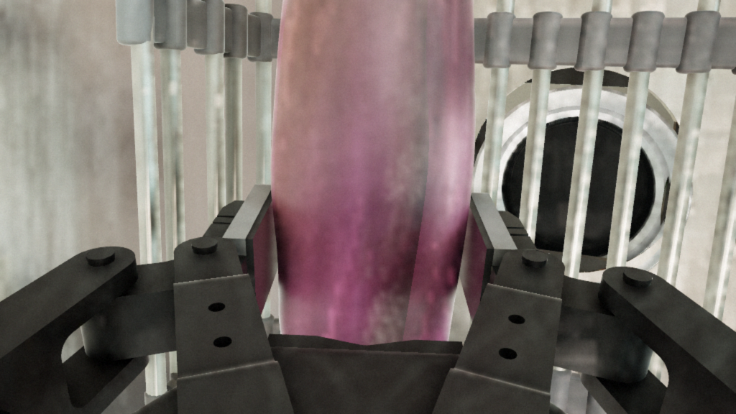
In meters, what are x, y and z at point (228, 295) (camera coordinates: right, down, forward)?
(-0.022, 0.014, 0.088)

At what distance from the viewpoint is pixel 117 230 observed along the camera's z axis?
21.5 centimetres

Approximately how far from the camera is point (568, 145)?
0.322m

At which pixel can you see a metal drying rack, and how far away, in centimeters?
[621, 43], 16.4 centimeters

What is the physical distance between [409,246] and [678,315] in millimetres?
54

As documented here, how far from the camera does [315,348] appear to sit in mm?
86

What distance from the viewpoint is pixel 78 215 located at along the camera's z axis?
0.196 m

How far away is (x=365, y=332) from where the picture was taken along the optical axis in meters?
0.130

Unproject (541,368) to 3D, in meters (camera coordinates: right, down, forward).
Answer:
(0.023, 0.021, 0.074)

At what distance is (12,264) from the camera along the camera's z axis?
0.174m

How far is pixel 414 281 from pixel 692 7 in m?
0.230

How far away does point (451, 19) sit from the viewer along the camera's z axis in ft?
0.396

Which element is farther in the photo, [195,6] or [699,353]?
[195,6]

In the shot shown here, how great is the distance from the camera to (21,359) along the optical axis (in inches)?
3.28

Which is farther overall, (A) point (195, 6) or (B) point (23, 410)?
(A) point (195, 6)

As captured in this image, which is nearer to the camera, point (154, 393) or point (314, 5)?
point (314, 5)

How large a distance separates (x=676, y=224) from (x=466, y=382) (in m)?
0.128

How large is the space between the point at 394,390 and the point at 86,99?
0.166 m
